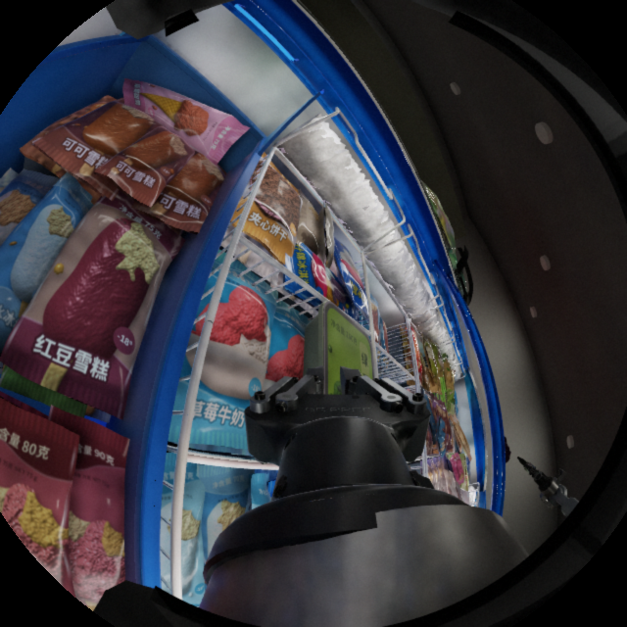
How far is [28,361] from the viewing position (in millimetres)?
98

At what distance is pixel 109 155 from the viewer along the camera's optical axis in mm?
171

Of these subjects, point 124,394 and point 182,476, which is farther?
point 124,394

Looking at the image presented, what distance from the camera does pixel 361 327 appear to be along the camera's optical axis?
0.36 metres

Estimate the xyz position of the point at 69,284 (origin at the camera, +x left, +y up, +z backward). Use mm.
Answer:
(191, 23, -134)

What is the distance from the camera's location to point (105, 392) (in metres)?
0.15

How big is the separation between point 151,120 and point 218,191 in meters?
0.15

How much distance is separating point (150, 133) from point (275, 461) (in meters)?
0.36

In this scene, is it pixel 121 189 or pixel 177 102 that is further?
pixel 177 102

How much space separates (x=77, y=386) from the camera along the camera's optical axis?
5.08 inches

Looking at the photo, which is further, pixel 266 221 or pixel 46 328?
pixel 266 221

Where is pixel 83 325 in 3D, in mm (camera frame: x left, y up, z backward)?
(174, -9, -139)

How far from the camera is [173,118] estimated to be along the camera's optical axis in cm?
24.1

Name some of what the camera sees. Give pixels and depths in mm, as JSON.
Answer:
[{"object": "pink ice cream packet", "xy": [213, 138], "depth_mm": 288}]

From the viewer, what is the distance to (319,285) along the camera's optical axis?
0.32m

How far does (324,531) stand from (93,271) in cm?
23.1

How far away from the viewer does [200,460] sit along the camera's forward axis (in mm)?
114
